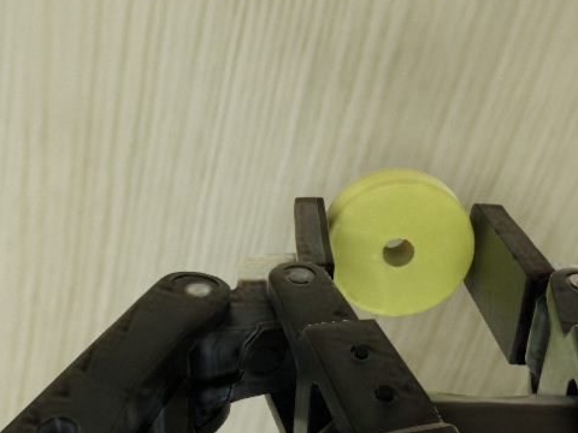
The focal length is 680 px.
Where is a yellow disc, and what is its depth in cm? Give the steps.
Position in the image: (358, 260)
Edges: (394, 168), (410, 313)
Span in the image = √((410 - 394)² + (313 - 168)²) = 146 px
Real span ≈ 3.7 cm
Distance from the camera = focal length × real span / span in the image = 680 × 3.7 / 146 = 17.2 cm
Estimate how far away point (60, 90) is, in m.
0.195
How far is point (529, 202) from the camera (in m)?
0.209
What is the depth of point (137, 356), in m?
0.099
